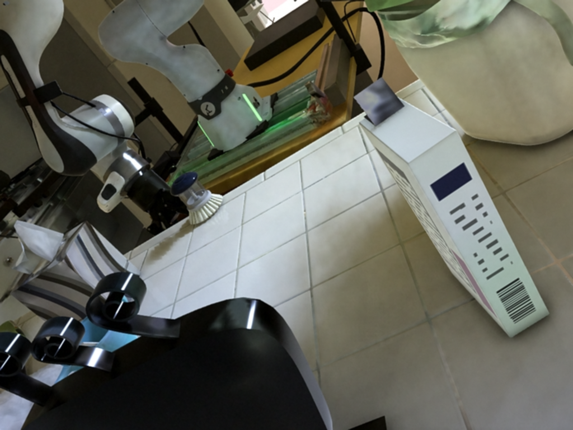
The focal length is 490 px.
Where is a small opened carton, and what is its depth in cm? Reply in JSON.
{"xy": [465, 200], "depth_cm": 30.5}
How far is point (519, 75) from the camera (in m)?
0.46
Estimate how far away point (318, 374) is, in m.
0.45
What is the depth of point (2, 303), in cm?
208.6
